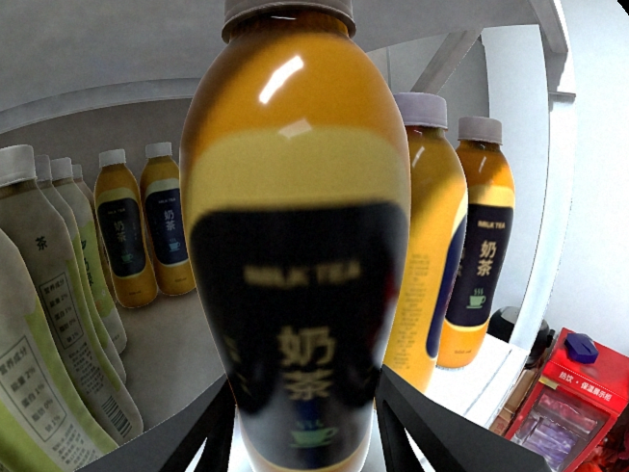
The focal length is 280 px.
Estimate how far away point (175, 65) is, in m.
0.310
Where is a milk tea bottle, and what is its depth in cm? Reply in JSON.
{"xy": [309, 264], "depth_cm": 5.6}
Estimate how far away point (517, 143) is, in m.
1.009
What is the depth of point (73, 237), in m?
0.165
